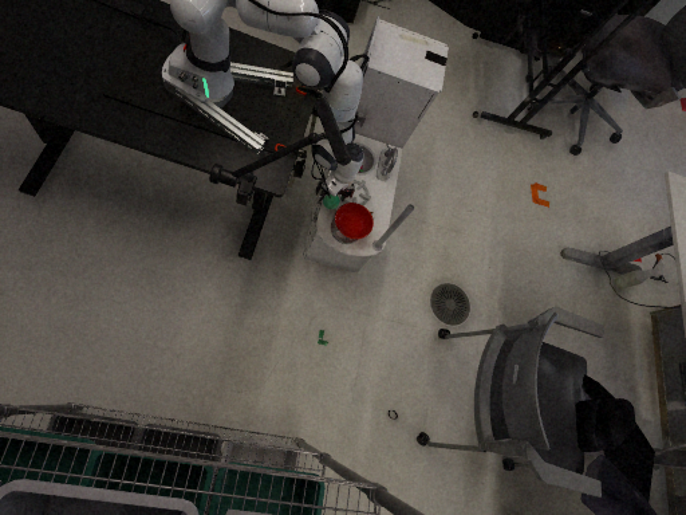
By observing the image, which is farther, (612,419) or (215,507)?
(612,419)

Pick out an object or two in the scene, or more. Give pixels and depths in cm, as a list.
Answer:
- red bowl (362,223): 176.4 cm

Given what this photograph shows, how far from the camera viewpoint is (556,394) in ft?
5.688

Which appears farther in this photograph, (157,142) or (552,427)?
(552,427)

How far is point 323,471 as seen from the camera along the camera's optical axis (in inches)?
49.66

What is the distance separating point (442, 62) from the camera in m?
1.698

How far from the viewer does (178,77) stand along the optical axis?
52.92 inches

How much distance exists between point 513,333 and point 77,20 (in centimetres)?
193.0

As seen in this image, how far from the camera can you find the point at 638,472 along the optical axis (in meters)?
1.666

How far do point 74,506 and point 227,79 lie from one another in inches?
46.82

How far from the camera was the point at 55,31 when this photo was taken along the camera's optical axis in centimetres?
140.8

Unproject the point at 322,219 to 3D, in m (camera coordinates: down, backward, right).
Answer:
(-0.156, -1.762, -0.085)

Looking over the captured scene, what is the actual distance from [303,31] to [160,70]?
0.632m

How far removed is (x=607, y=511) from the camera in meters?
1.559

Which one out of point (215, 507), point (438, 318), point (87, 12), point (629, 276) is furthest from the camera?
point (629, 276)

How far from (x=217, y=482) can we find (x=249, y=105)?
1155 mm

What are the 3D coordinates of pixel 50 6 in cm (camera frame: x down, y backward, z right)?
(-83.6, -143.4, -97.4)

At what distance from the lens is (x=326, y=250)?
200.3cm
